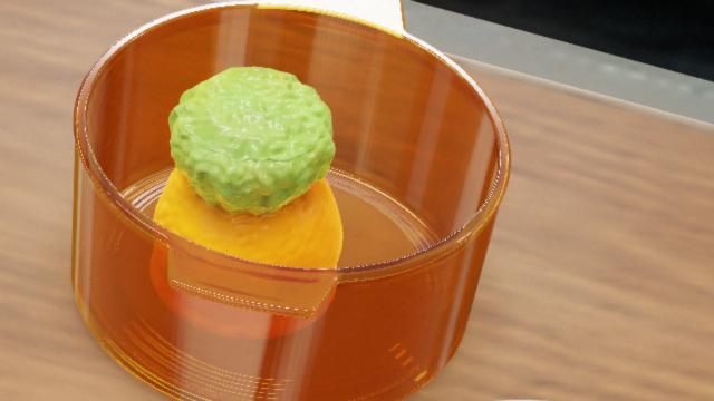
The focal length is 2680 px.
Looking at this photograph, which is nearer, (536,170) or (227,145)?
(227,145)

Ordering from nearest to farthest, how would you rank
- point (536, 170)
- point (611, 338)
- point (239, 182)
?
point (239, 182)
point (611, 338)
point (536, 170)

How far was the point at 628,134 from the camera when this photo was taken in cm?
59.1

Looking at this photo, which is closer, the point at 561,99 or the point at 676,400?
the point at 676,400

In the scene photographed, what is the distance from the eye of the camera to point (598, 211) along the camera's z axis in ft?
1.866

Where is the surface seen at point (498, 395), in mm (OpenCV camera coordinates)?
(27, 38, 521)

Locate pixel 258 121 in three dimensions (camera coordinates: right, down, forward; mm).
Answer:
(-18, -15, 499)

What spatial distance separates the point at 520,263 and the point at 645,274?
0.026 m

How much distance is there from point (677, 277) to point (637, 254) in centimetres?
1.0

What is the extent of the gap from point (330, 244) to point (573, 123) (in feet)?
0.306

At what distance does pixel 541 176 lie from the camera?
575 mm

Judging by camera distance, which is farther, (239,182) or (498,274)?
(498,274)

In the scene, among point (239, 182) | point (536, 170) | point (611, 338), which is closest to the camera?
point (239, 182)

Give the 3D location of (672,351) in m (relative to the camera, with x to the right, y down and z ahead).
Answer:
(0.063, 0.030, 0.538)

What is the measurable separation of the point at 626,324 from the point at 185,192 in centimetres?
9.6

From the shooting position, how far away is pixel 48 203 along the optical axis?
54.8 centimetres

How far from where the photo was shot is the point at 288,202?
1.672 ft

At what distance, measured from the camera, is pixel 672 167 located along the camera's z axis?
584mm

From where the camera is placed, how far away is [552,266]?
1.815ft

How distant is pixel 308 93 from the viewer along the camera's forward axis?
1.671 ft

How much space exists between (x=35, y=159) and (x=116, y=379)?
0.066 meters

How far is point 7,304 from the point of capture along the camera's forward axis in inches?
20.59
